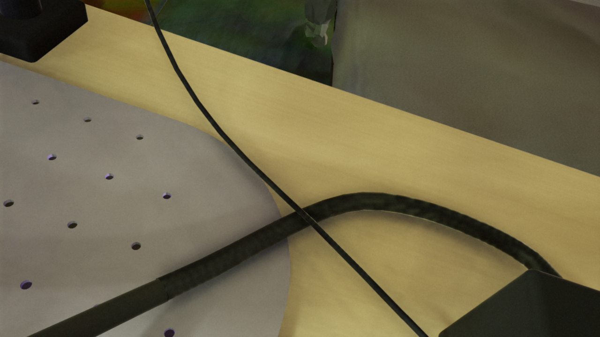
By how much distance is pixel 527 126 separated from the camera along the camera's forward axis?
0.998m

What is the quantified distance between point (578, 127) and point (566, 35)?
0.570 m

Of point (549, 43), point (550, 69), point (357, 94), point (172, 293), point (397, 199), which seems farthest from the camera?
point (549, 43)

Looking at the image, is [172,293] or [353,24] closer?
[172,293]

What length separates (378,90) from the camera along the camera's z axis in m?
0.948

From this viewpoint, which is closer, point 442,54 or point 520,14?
point 442,54

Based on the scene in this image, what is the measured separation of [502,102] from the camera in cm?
104.6

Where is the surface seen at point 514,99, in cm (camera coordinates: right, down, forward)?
(56.4, -18.1, 106.8)

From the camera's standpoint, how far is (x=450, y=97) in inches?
39.86

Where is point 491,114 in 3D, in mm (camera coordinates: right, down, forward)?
(469, -131, 994)

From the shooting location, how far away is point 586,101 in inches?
44.82

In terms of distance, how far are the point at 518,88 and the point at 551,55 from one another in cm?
30.8

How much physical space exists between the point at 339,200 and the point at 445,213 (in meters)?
0.078

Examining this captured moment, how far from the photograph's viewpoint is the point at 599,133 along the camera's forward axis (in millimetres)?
1046

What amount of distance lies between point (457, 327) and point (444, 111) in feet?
2.694

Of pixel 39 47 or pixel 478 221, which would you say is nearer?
pixel 478 221

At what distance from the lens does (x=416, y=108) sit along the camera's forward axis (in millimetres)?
935

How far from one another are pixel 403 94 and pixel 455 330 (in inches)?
31.61

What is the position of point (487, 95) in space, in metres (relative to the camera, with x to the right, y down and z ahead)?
(0.483, -0.188, 1.049)

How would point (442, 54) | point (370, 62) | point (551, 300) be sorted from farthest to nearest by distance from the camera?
point (442, 54) > point (370, 62) > point (551, 300)

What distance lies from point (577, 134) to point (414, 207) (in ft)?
3.199

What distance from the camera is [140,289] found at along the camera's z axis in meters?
0.197

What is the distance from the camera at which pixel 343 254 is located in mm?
236
